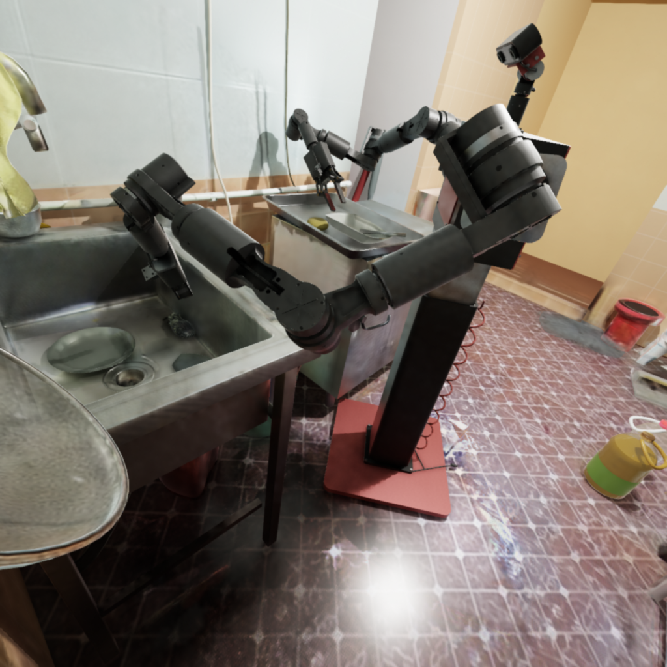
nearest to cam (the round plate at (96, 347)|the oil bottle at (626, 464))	The round plate
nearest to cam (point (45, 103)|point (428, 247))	Point (428, 247)
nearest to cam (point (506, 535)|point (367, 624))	Point (367, 624)
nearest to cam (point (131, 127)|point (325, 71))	Point (131, 127)
